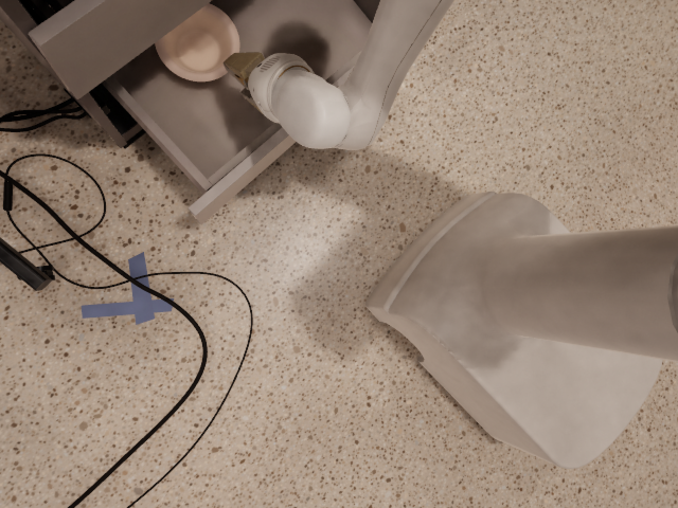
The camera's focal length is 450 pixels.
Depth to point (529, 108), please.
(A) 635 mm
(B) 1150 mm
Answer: (B)
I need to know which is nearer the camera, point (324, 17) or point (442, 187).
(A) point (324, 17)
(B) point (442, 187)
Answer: (A)
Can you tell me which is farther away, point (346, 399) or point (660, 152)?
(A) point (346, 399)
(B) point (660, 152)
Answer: (B)
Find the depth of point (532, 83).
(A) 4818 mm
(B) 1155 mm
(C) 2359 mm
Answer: (B)
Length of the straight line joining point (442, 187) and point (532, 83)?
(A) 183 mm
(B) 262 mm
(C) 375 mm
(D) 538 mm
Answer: (C)
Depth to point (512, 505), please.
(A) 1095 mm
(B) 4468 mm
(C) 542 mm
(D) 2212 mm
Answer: (A)
